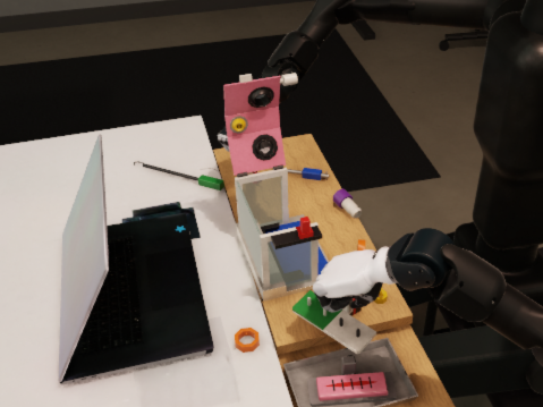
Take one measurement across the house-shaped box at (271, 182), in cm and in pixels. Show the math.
True size ≈ 39.8 cm
Edges: (254, 79), (290, 294)
Size in pixels = √((290 - 254)² + (294 - 79)²) = 218 px
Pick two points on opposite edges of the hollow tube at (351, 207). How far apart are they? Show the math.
True size ≈ 7.1 cm
Edges: (336, 192), (360, 216)
Size in pixels = √((360 - 336)² + (216 - 192)²) = 34 px
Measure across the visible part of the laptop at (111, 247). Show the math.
True size ≈ 39.9 cm
Edges: (91, 154), (137, 368)
Size in pixels = √((137 - 91)² + (368 - 154)²) = 219 px
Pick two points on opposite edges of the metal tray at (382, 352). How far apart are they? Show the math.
True size ≈ 18.9 cm
Edges: (294, 397), (403, 366)
Size in pixels = √((403 - 294)² + (397 - 366)²) = 113 px
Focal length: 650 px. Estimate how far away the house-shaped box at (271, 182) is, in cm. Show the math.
Depth = focal length × true size / size in pixels = 650 × 39.8 / 218 = 118.7 cm
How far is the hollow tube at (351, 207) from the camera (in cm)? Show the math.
Depth = focal length × true size / size in pixels = 650 × 7.1 / 34 = 135.7 cm
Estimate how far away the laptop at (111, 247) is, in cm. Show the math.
Depth = focal length × true size / size in pixels = 650 × 39.9 / 219 = 118.4 cm
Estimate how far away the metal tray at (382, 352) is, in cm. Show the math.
Depth = focal length × true size / size in pixels = 650 × 18.9 / 113 = 108.7 cm
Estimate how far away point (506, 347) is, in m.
1.296
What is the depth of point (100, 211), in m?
1.046
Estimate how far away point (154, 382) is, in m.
1.048
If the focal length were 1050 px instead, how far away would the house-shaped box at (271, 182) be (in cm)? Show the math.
Depth = focal length × true size / size in pixels = 1050 × 39.8 / 218 = 191.7 cm
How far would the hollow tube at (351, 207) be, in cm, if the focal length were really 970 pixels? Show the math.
Depth = focal length × true size / size in pixels = 970 × 7.1 / 34 = 202.6 cm
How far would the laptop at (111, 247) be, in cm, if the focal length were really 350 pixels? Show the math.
Depth = focal length × true size / size in pixels = 350 × 39.9 / 219 = 63.8 cm
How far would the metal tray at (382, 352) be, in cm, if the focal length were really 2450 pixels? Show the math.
Depth = focal length × true size / size in pixels = 2450 × 18.9 / 113 = 409.8 cm
